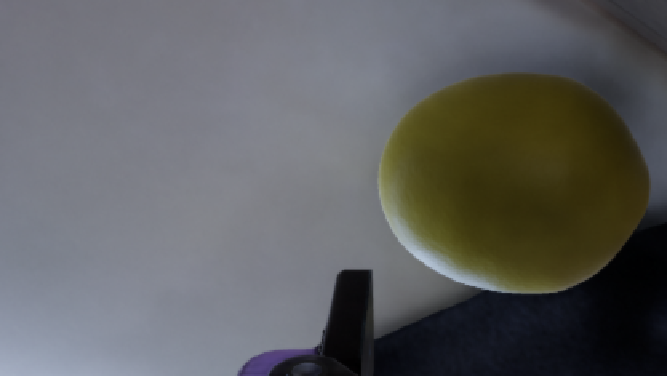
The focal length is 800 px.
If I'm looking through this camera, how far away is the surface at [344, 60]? about 26.7 cm
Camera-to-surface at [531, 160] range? about 20.7 cm
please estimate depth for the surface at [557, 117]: about 21.1 cm
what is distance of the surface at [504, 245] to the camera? about 21.3 cm
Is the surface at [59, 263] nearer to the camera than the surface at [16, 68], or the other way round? the surface at [16, 68]
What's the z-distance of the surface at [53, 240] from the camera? about 34.2 cm
